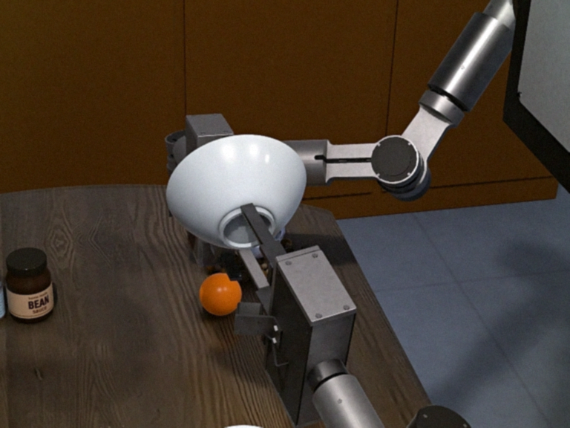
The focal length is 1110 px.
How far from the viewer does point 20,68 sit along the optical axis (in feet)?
8.91

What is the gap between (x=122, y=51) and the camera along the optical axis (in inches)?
108.40

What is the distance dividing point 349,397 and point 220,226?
9.33 inches

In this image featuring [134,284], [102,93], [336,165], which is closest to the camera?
[336,165]

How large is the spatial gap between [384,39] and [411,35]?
0.07 m

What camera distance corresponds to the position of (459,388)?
8.370 feet

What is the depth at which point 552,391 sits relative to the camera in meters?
2.56

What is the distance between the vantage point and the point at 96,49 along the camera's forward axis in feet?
8.97

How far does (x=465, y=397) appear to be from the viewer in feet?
8.28

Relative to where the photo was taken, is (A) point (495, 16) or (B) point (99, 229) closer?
(A) point (495, 16)

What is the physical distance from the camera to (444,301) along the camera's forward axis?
9.351 feet

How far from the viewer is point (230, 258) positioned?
1.22 metres

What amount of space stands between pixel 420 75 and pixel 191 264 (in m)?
1.50

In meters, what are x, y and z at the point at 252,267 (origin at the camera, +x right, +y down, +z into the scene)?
(-0.032, 0.052, 1.099)

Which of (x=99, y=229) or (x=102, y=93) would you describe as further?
(x=102, y=93)

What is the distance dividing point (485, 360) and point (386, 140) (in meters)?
1.37

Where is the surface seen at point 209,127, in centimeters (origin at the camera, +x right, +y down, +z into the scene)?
(-8.5, -9.8, 126.0)
